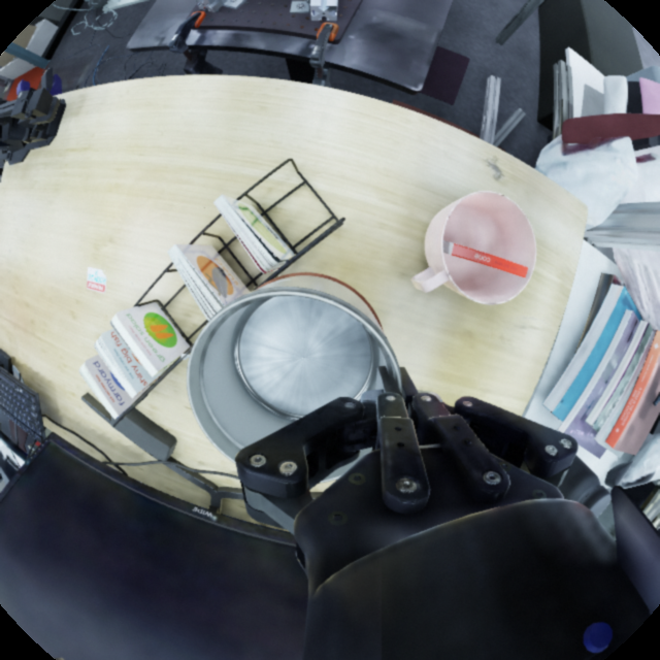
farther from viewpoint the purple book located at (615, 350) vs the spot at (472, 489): The purple book located at (615, 350)
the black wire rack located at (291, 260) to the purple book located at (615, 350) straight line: 22.2 inches
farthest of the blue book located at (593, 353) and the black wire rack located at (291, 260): The blue book
